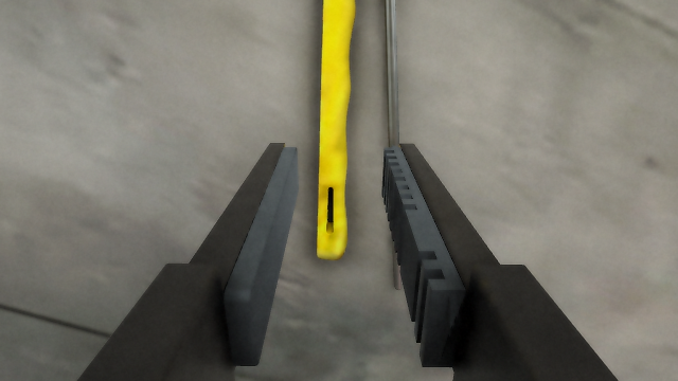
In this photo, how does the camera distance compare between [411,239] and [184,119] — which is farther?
[184,119]

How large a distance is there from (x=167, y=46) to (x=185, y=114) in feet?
0.073

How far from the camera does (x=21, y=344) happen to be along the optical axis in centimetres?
17.8

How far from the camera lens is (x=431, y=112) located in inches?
5.28

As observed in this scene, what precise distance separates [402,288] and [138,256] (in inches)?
4.25

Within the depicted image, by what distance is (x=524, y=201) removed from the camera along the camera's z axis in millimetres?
148

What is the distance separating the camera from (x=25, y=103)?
0.437 feet

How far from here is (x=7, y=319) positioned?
17.2 cm

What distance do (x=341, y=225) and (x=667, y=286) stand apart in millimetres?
140

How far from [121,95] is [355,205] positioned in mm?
89

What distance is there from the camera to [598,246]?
6.12 inches

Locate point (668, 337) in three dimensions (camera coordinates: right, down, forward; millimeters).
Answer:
(146, 65, 175)

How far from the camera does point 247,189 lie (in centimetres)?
6.9

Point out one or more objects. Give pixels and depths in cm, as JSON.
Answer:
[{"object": "thin metal rod", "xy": [392, 111], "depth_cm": 13.0}]

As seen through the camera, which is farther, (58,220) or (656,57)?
(58,220)

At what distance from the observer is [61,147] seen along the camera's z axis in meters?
0.140

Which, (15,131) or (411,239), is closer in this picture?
(411,239)

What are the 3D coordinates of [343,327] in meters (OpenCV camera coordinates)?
(0.002, 0.060, 0.173)
